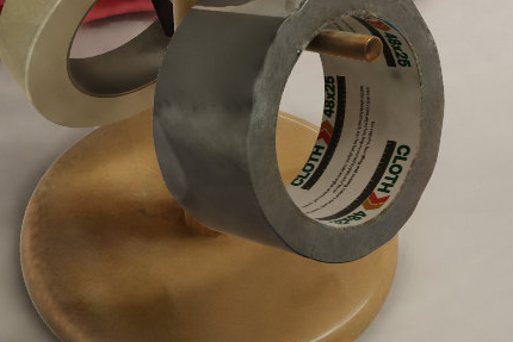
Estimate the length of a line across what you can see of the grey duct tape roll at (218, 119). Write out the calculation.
Actual size ≈ 11.3 cm
Edges: (152, 125), (444, 104)
Size in the image = sqrt((444 - 152)^2 + (125 - 104)^2) = 293 px
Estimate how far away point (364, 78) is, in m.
0.50
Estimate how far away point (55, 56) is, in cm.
50.6
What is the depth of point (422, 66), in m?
0.48
